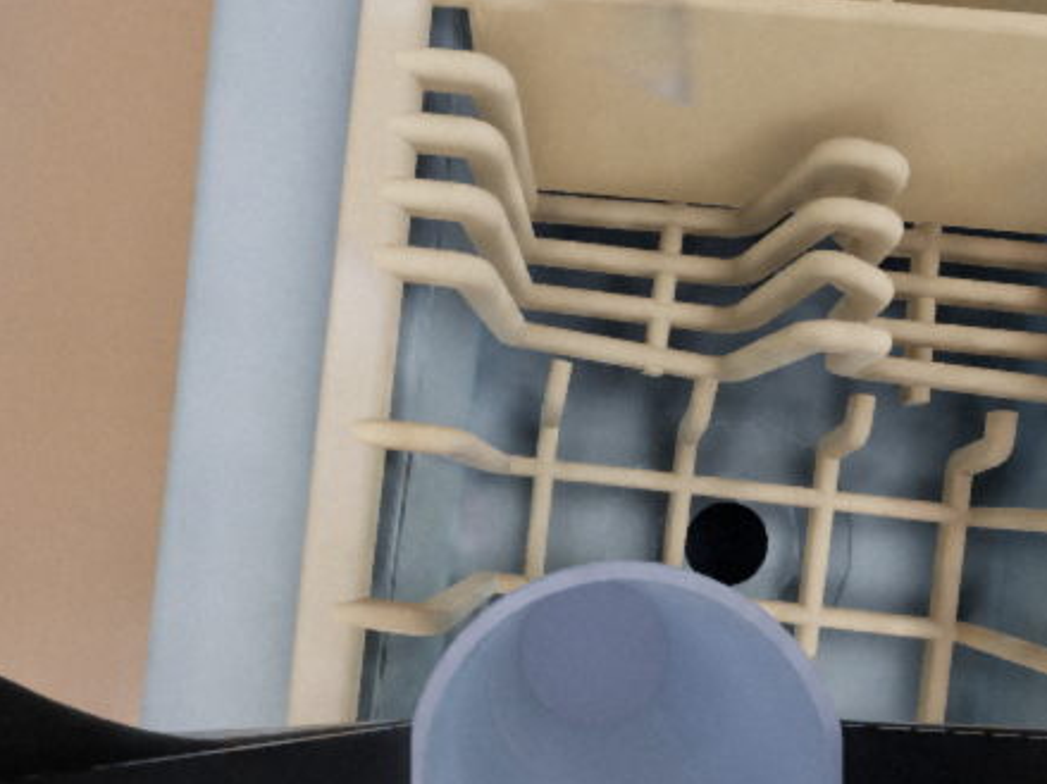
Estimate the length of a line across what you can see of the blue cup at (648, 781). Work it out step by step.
Real size ≈ 4.7 cm
Edges: (413, 781), (841, 781)
Size in the image = 841 − 413 = 428 px
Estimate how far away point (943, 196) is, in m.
0.138
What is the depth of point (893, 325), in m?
0.143
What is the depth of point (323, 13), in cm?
11.4
